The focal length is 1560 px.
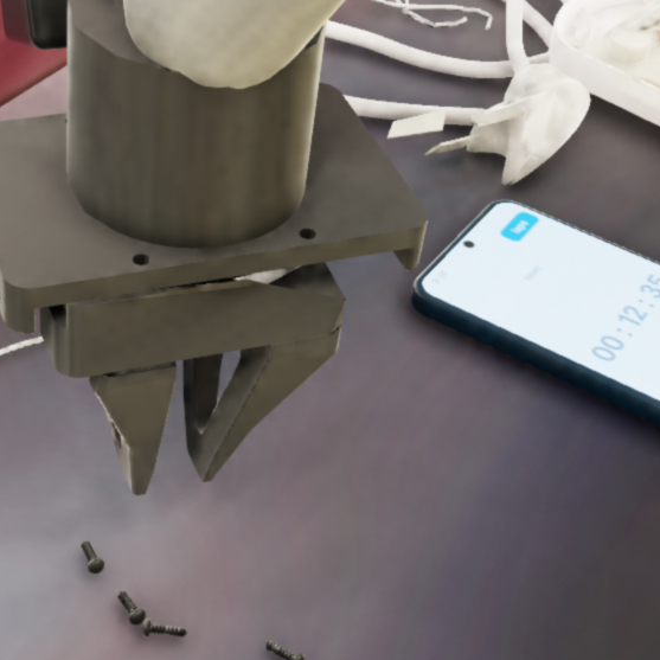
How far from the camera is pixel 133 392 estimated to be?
1.202ft

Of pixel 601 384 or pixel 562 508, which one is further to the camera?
pixel 601 384

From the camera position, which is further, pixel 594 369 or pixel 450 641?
pixel 594 369

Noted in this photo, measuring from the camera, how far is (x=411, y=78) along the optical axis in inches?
26.61

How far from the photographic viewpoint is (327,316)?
14.73 inches

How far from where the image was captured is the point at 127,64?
1.065ft

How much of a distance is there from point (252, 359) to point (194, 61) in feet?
0.299

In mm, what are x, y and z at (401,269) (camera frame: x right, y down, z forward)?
(26, -22, 570)

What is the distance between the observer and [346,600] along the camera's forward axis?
445mm

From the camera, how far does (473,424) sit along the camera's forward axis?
0.509m

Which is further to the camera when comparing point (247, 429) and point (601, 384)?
point (601, 384)

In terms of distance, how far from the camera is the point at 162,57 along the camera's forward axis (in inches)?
12.65

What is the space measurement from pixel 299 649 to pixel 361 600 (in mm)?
27

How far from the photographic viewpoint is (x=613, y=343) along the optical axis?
0.536 meters

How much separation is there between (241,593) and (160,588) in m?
0.023

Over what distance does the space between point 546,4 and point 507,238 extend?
0.682 ft

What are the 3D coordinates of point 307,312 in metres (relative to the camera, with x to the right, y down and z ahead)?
(-0.005, -0.004, 0.372)

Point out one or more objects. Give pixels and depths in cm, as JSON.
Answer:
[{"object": "phone", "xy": [657, 343], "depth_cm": 53.9}, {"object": "white power cable", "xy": [512, 125], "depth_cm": 62.3}]
